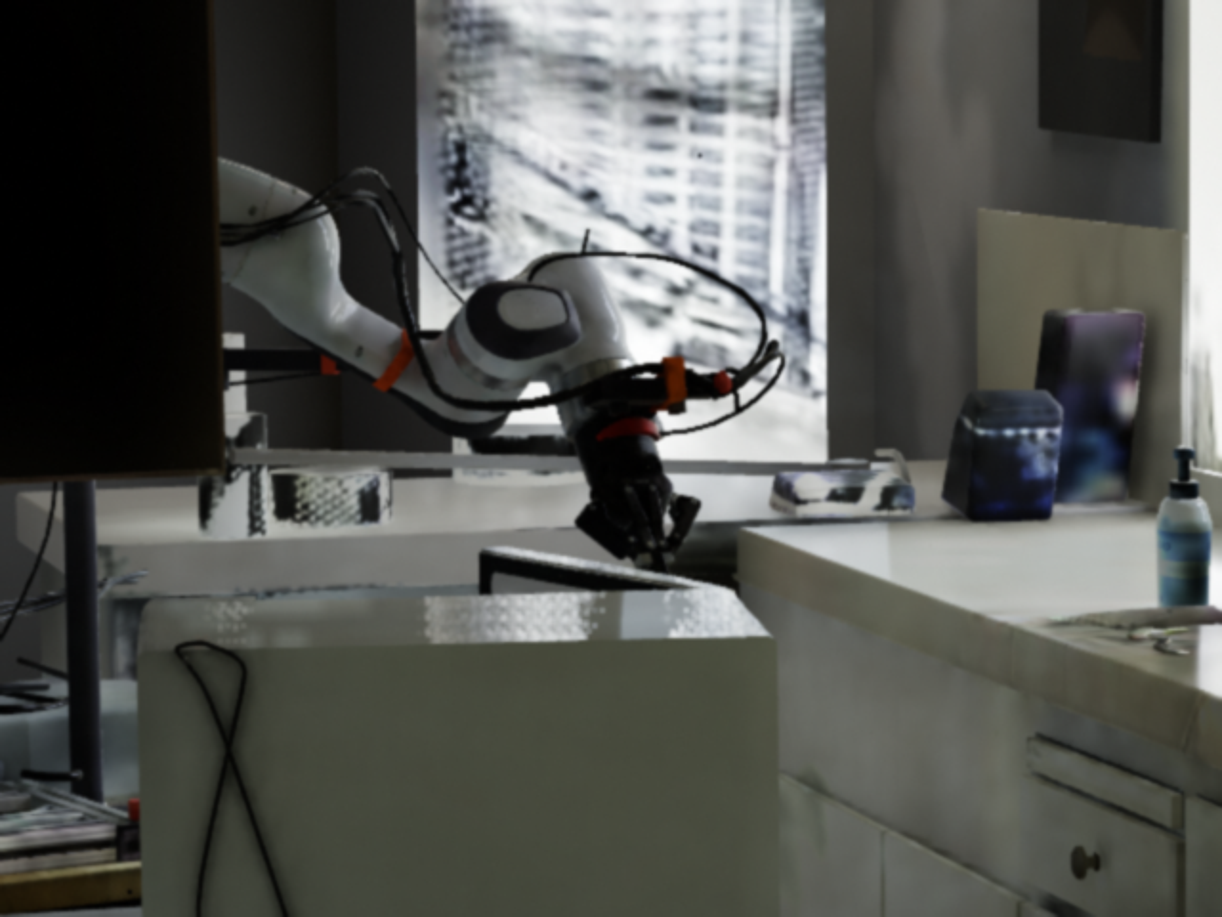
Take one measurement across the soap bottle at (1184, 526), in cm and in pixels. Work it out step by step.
True size ~ 5.8 cm
Edges: (1155, 526), (1212, 526)
Size in pixels = 1212 - 1155 = 57 px
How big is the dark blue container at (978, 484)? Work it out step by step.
True size ~ 15.9 cm
Edges: (995, 521), (1009, 390)
Size in pixels = sqrt((1009 - 995)**2 + (521 - 390)**2) = 132 px
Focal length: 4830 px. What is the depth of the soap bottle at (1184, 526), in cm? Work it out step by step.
Depth = focal length * true size / size in pixels = 4830 * 5.8 / 57 = 491.5 cm
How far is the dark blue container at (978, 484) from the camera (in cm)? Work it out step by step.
Depth = focal length * true size / size in pixels = 4830 * 15.9 / 132 = 581.8 cm
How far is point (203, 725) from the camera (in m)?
3.959
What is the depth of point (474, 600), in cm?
427.7
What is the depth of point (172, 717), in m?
3.956
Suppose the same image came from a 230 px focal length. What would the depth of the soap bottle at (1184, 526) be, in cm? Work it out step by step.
Depth = focal length * true size / size in pixels = 230 * 5.8 / 57 = 23.4 cm
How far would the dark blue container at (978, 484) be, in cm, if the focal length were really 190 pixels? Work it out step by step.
Depth = focal length * true size / size in pixels = 190 * 15.9 / 132 = 22.9 cm
